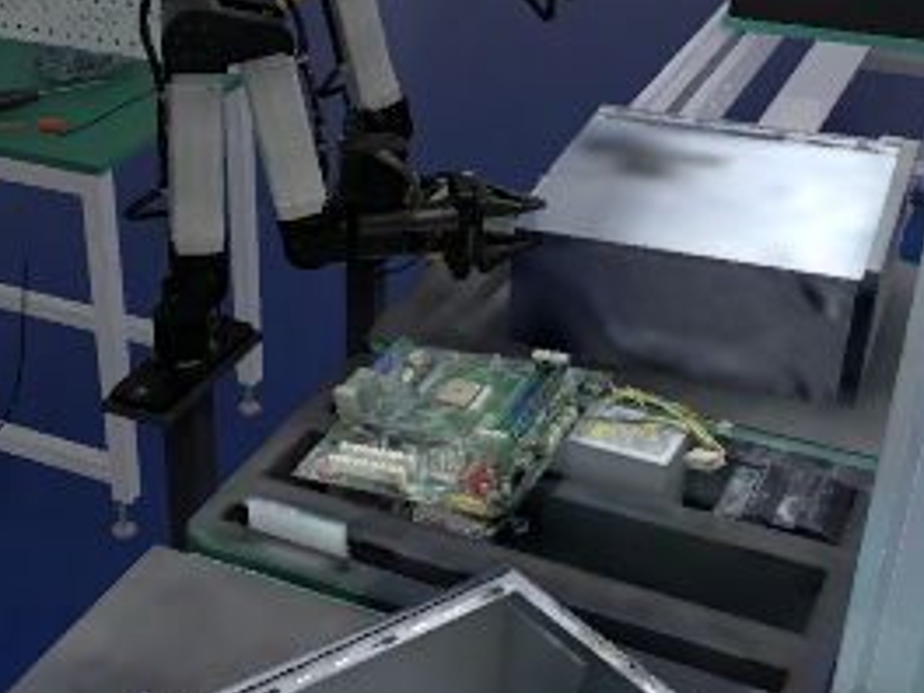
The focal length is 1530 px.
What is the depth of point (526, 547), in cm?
153.6
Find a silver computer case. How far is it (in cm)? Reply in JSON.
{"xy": [796, 341], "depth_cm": 157.7}
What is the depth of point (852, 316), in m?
1.539
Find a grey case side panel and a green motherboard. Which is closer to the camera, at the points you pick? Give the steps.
Grey case side panel: pixel (638, 173), depth ~ 173.2 cm
Green motherboard: pixel (467, 446), depth ~ 151.9 cm
Comparison: 151.9 < 173.2
Closer to the camera: green motherboard
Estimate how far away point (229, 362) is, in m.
1.684
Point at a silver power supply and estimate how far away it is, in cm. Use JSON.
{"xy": [659, 463], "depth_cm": 146.7}
